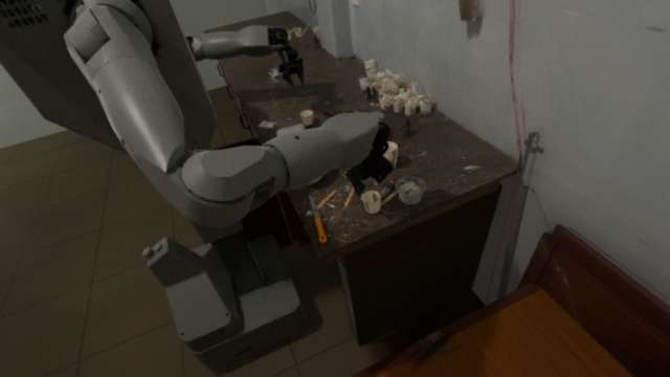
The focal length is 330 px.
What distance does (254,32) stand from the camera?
1.35 m

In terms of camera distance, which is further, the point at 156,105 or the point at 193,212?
the point at 156,105

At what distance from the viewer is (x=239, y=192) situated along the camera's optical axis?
500 mm

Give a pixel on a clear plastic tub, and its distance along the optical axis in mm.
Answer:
(415,179), 1062 mm

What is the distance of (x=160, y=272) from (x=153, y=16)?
3.095 feet

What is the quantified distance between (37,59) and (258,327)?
117.6 cm

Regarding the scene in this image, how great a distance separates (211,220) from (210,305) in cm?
101.4

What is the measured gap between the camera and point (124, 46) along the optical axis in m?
0.60

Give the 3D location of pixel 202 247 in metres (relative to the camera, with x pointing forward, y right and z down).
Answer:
(1.636, -0.652, 0.291)

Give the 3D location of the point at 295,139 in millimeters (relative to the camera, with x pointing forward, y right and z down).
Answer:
(612, -72, -90)

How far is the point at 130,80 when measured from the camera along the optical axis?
553mm

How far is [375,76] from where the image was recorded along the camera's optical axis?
5.365 feet

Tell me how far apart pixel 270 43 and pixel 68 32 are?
85.5 centimetres

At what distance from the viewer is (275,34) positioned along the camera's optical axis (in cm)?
134.8

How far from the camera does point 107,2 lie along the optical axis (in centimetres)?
70.0

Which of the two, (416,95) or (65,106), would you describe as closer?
(65,106)

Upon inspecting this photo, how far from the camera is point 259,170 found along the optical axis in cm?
53.2

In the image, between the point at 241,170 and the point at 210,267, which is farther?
the point at 210,267
